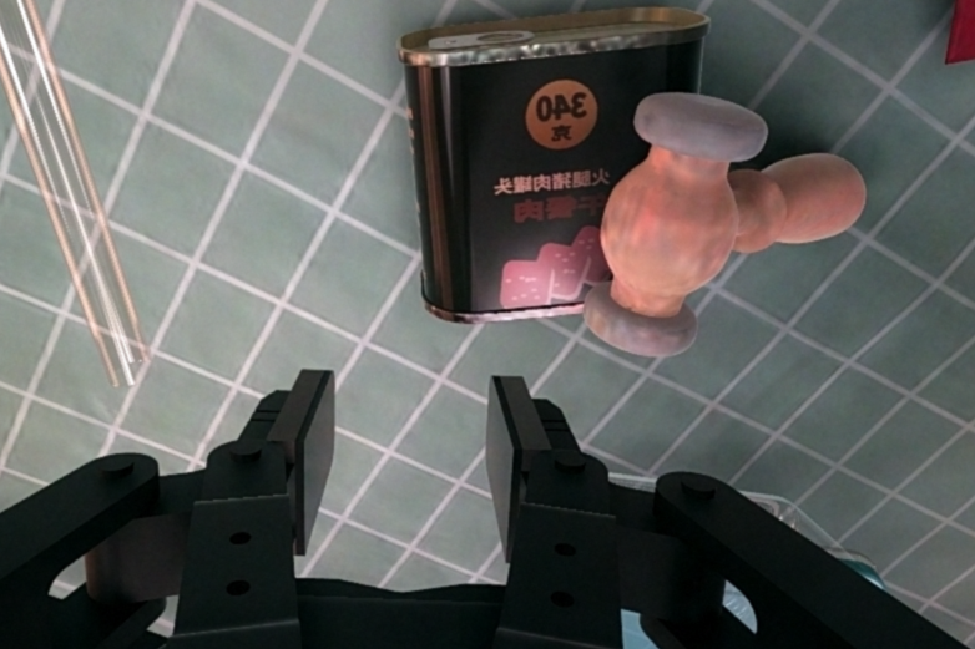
[request] What's the left-right and up-down distance between where the gripper is pointing and the clear glass tube near (43, 101)?
A) 128 mm left, 67 mm up
B) 128 mm right, 67 mm down
C) 128 mm left, 67 mm down
D) 128 mm right, 67 mm up
[reply] A
[request] Is the gripper going to be short of the clear glass tube near (43, 101) even after moving 250 mm in the direction it points?
A) Yes
B) No
[reply] B
[request] Estimate the distance from the fingertips to the wooden toy hammer near (676, 251).
A) 173 mm
B) 51 mm
C) 94 mm
[reply] C
[request] How far ahead of the fingertips, along the approach axis, is the spot at pixel (399, 380)?
A) 161 mm
B) 20 mm
C) 81 mm
D) 41 mm
[reply] A
[request] How far do the fingertips need to slide left or right to match up with the spot at pixel (399, 380)? Measure in mm.
[reply] 8 mm left.
